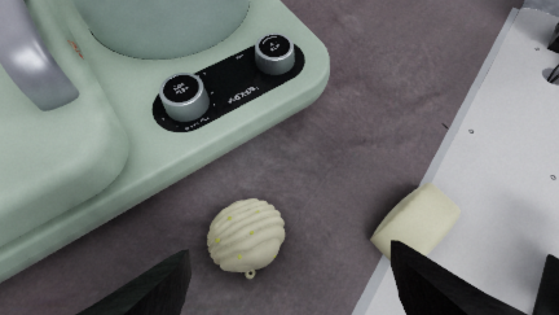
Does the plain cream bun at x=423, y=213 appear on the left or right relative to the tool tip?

right

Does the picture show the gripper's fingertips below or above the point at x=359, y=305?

above

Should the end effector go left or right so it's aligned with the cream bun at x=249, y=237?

left

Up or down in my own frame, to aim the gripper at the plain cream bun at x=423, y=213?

down

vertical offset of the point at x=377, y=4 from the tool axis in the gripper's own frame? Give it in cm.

12.7 cm up

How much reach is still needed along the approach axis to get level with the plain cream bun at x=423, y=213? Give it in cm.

11.5 cm

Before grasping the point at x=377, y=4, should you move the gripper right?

yes

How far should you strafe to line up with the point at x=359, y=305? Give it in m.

0.049 m to the right

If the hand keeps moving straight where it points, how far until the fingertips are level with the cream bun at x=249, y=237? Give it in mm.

112 mm

